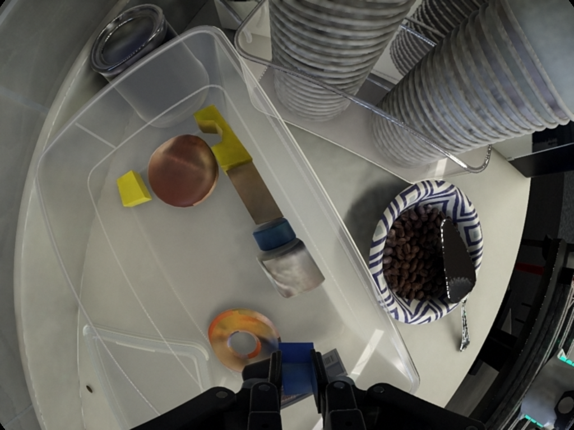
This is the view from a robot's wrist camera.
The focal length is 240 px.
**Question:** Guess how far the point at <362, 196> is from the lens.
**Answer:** 0.252 m.

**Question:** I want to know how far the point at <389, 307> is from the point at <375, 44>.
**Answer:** 0.222 m.

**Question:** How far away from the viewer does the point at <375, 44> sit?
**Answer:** 0.120 m.

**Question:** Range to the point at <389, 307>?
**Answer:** 0.212 m.

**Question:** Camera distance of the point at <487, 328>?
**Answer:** 0.257 m.

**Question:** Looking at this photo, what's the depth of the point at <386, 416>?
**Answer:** 0.083 m.

